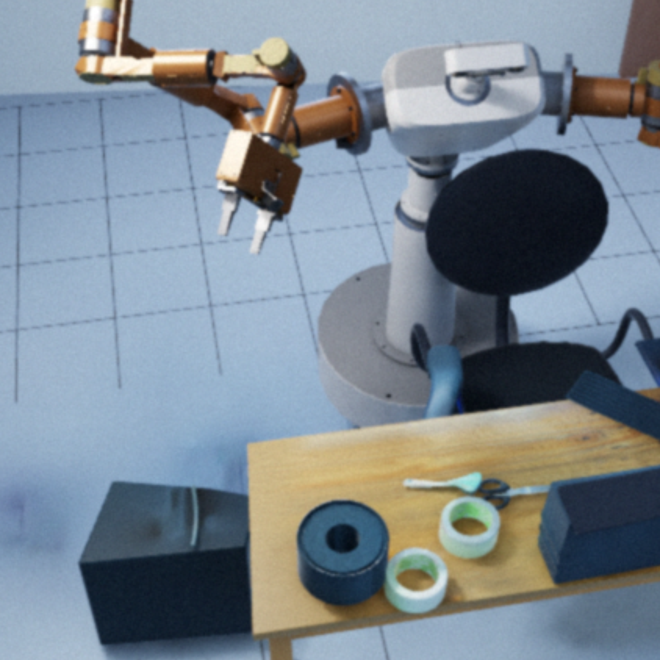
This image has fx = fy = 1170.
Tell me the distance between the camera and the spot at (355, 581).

6.5ft

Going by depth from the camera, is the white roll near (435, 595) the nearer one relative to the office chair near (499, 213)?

yes

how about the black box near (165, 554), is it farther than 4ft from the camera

yes

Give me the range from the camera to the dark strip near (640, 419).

7.6ft

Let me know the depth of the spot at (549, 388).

9.0ft

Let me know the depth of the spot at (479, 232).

8.6ft

